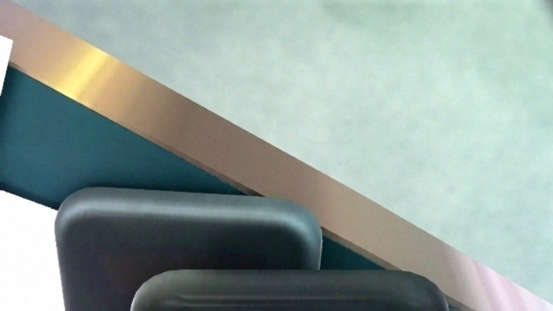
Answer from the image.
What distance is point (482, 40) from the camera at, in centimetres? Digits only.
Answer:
90.2
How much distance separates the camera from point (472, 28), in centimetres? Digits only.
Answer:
89.5
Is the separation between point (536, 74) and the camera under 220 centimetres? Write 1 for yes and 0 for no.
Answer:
1
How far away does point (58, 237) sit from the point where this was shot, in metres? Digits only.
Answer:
0.129
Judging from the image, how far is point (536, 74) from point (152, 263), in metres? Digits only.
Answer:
0.899
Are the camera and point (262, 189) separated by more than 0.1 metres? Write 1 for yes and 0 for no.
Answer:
1
